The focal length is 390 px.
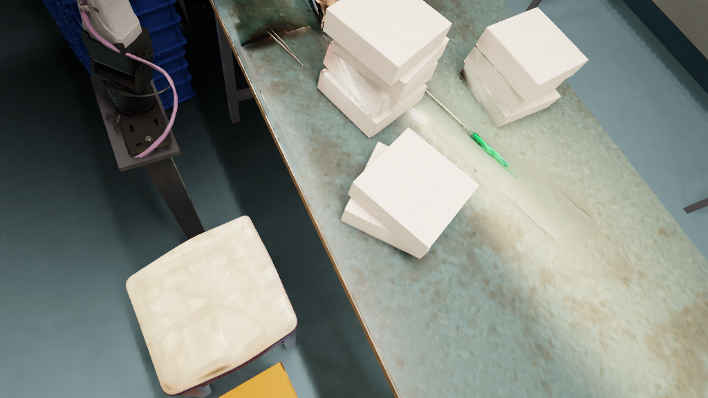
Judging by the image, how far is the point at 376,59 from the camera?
0.675 metres

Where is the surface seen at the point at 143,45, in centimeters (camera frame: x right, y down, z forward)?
(-32.9, -24.0, 61.6)

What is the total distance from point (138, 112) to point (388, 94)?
0.454 metres

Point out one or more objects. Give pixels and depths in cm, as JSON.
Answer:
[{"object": "white box", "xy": [392, 44], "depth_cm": 67.1}]

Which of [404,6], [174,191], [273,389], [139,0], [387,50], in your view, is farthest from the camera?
[139,0]

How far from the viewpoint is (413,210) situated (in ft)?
2.185

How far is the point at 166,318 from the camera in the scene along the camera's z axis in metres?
0.812

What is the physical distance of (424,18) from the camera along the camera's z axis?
715 mm

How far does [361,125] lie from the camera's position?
32.35 inches

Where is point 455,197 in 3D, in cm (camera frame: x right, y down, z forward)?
(17.9, -0.2, 69.2)

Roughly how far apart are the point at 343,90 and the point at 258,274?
0.444 meters

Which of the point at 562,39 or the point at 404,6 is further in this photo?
the point at 562,39

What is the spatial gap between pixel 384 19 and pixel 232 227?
557mm

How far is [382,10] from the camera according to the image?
27.59 inches

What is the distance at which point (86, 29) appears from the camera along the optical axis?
22.33 inches

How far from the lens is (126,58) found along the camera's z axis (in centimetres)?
59.0

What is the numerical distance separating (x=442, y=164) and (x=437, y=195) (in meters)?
0.068

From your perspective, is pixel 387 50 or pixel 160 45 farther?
pixel 160 45
